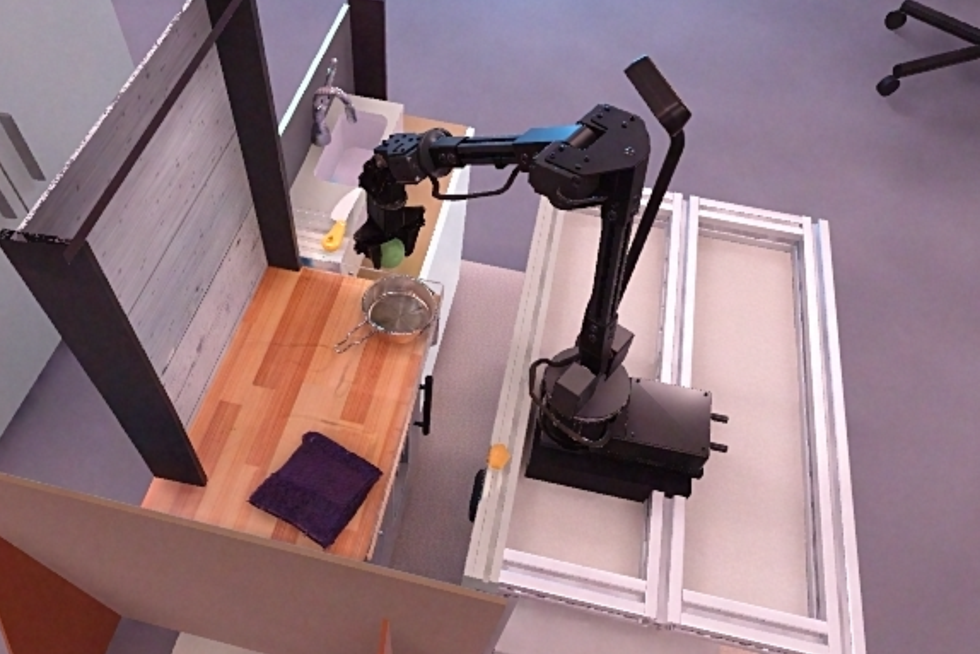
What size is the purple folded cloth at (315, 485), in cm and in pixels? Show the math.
Actual size ~ 10.7 cm
Endpoints: (289, 524), (343, 446)
Size in pixels = sqrt((343 - 289)**2 + (524 - 446)**2) = 95 px
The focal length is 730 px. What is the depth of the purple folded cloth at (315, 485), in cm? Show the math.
Depth = focal length * actual size / size in pixels = 730 * 10.7 / 95 = 82.2 cm
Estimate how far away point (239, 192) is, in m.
0.86
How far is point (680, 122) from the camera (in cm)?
64.0
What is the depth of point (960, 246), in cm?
178.1
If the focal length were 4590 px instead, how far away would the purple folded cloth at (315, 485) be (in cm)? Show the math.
Depth = focal length * actual size / size in pixels = 4590 * 10.7 / 95 = 517.0 cm
